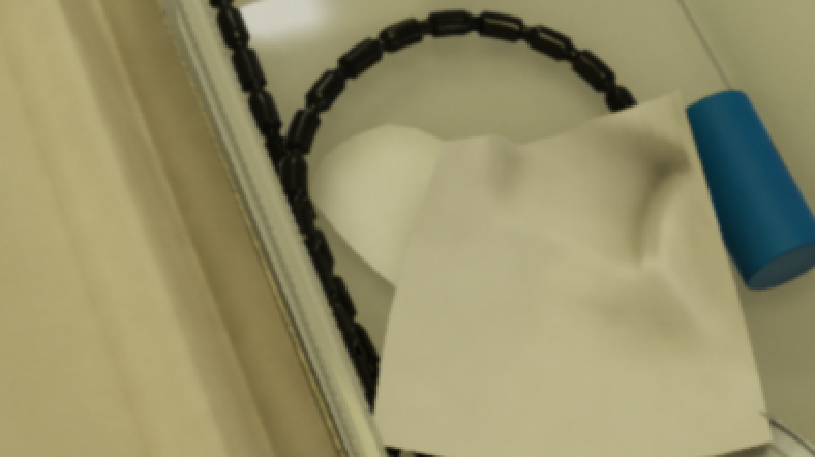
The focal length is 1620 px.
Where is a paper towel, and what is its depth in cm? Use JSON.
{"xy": [505, 317], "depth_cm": 50.0}
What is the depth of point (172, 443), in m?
0.410
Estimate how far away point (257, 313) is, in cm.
46.3
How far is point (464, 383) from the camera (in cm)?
48.4
